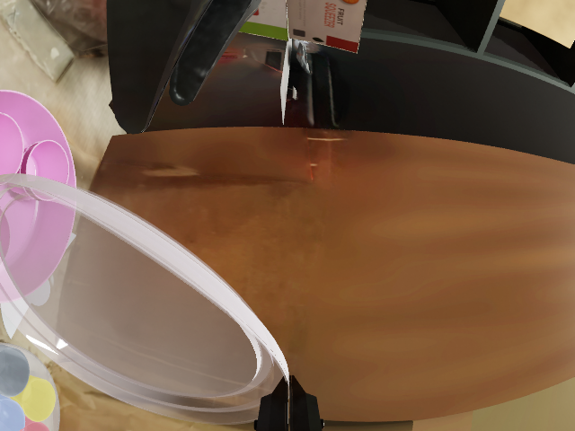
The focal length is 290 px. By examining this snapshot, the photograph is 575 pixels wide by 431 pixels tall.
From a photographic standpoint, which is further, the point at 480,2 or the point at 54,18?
the point at 480,2

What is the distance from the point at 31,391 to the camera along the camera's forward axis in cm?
26.0

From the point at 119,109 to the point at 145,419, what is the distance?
444 mm

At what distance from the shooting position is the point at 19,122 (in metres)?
0.26

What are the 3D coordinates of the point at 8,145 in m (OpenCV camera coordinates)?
(-0.332, -0.084, 0.217)

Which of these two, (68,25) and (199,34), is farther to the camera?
(68,25)

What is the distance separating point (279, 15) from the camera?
0.33 m

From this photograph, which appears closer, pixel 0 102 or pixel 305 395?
pixel 305 395

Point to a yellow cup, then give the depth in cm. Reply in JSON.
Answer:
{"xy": [42, 401], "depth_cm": 25.7}

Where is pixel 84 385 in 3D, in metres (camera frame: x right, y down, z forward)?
(-0.328, 0.275, 0.321)

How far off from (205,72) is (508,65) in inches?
42.29

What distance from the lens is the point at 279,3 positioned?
0.31 m

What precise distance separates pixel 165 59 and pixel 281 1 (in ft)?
1.21

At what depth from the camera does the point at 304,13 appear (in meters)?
0.33

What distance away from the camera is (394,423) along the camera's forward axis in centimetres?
29.5

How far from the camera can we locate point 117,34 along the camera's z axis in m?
0.04

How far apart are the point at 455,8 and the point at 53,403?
1501mm

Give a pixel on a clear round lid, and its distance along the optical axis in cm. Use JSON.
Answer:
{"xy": [86, 302], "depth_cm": 15.5}

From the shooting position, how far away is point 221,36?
0.07 metres
